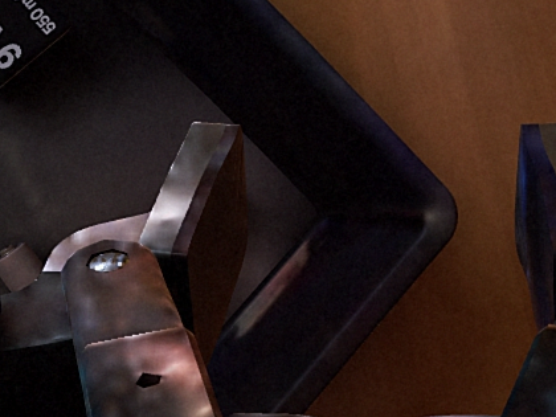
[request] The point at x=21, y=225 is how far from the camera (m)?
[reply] 0.362 meters
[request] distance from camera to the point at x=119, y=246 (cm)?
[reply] 16.6 centimeters
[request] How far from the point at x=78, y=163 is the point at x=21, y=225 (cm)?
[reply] 2.2 centimeters
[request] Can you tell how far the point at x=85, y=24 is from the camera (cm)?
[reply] 36.5 centimeters
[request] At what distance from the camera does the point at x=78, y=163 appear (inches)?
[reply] 14.4 inches
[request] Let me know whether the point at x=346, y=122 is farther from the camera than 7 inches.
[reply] yes
